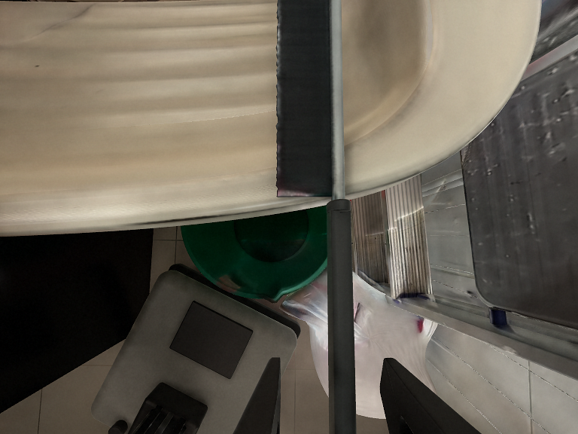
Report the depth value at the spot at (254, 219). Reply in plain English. Roughly 99.4 centimeters.
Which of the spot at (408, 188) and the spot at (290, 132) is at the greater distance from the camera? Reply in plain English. Probably the spot at (408, 188).
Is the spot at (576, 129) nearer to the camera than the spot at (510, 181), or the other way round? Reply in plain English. The spot at (576, 129), I think.
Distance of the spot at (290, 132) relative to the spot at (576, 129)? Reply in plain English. I'd say 31.1 centimeters.
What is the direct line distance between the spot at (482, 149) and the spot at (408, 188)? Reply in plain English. About 23.7 centimeters.
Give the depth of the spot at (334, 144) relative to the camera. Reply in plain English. Estimated at 9.5 centimeters.
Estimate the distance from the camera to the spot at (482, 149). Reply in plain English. Its depth is about 33.9 centimeters.
